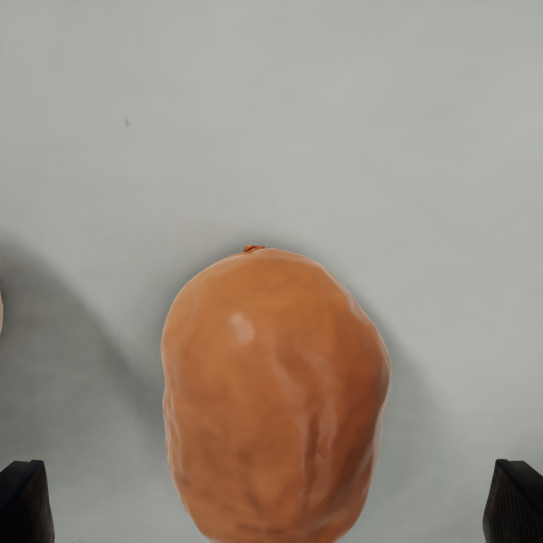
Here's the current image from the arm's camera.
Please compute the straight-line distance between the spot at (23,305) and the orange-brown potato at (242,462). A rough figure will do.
about 9 centimeters

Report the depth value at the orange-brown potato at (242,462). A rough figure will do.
about 12 centimeters

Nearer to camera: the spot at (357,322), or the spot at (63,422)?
the spot at (357,322)

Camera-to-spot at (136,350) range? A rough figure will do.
about 17 centimeters

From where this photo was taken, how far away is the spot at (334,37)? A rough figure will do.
about 13 centimeters

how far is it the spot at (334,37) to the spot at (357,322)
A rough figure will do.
about 7 centimeters

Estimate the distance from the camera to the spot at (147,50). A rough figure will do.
about 13 centimeters

